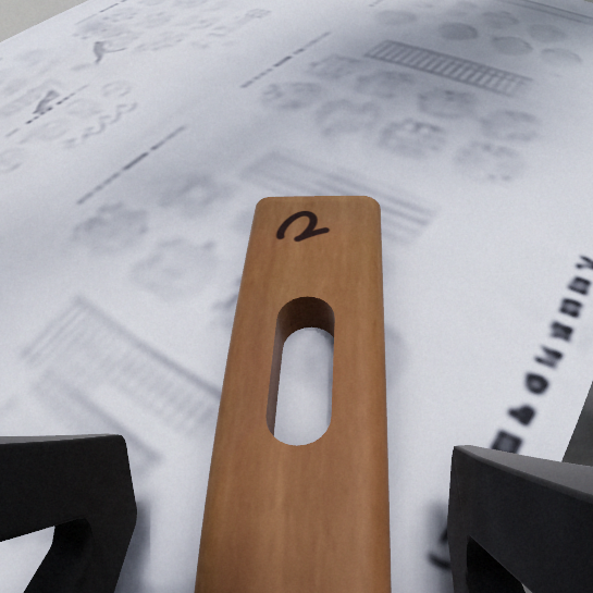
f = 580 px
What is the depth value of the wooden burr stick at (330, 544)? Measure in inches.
3.1
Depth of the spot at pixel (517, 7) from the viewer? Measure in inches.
8.5
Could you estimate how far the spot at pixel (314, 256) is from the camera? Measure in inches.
4.5
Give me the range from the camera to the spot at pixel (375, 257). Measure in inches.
4.5
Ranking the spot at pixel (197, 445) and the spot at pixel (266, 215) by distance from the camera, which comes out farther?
spot at pixel (266, 215)
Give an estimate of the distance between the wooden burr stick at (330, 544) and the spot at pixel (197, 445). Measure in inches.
1.3
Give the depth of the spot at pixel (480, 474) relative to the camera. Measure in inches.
2.2
